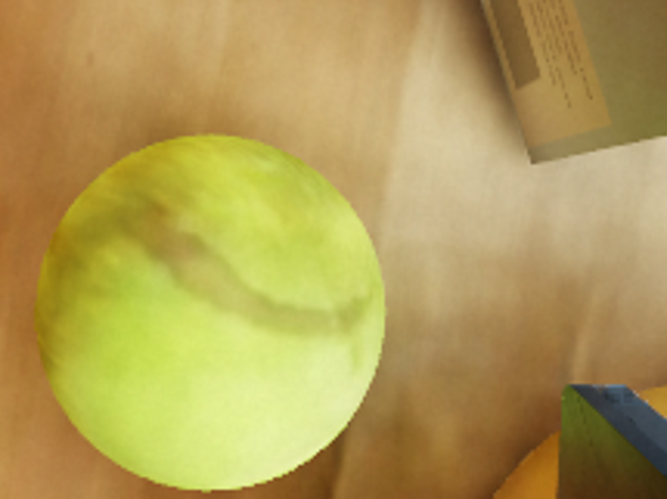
1. the depth at the green tennis ball at pixel <259, 308>?
The range from the camera to the green tennis ball at pixel <259, 308> is 12.0 cm.
2. Camera distance of pixel <345, 165>?
Relative to the camera, pixel <345, 165> sits at a depth of 18.2 cm.
3. Tell me how far into the scene pixel <370, 404> sits, measured from the camera.
Pixel <370, 404> lies at roughly 18.5 cm from the camera.
4. What depth would a depth sensor at the camera report for pixel <395, 137>?
In camera coordinates, pixel <395, 137> has a depth of 18.3 cm.
5. Let me know the depth of pixel <262, 17>.
The photo places pixel <262, 17> at a depth of 17.9 cm.
6. So how far away from us is pixel <178, 13> in this picture?
The distance between the lens and pixel <178, 13> is 17.7 cm.
